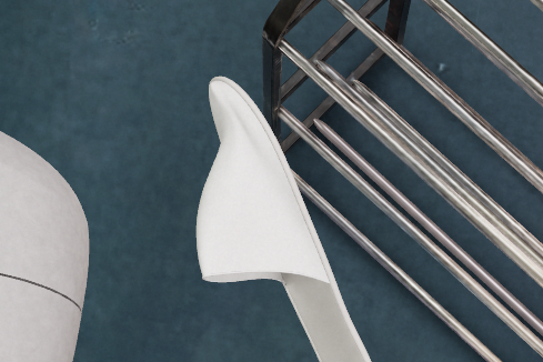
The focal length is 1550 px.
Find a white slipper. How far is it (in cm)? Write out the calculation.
Position in the image: (263, 195)
Opposite edges: (210, 281), (317, 236)
Span in pixels = √((317 - 210)² + (281 - 236)²) = 116 px
Physical span ≈ 8.3 cm
Distance from the camera = focal length · physical span / span in pixels = 1550 · 8.3 / 116 = 110.9 cm
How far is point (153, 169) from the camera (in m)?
1.564
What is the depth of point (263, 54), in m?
1.275
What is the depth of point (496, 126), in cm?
158.8
